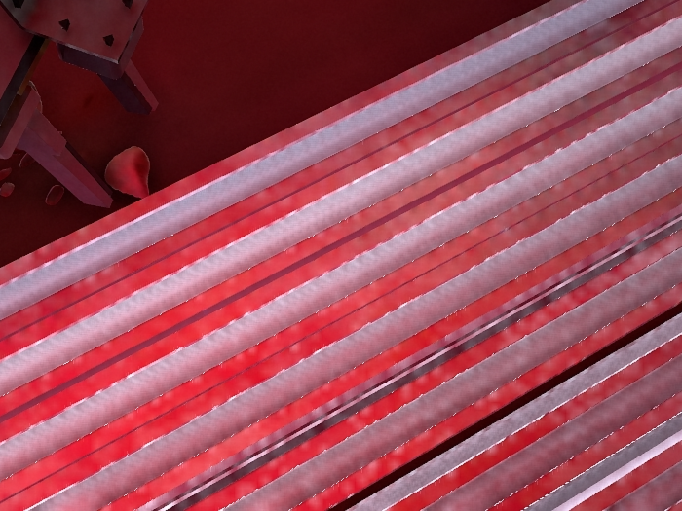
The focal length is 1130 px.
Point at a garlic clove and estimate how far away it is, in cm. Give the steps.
Location: (123, 179)
Opposite edges: (126, 192), (128, 149)
Size in pixels = √((128 - 126)² + (192 - 149)²) = 43 px
Real size ≈ 1.9 cm
Distance from the camera = focal length · real size / size in pixels = 1130 · 1.9 / 43 = 49.9 cm
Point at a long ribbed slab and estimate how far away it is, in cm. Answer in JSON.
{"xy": [659, 359], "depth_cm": 44.0}
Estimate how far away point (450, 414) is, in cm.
43.7
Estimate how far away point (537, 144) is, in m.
0.461
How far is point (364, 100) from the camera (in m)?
0.460
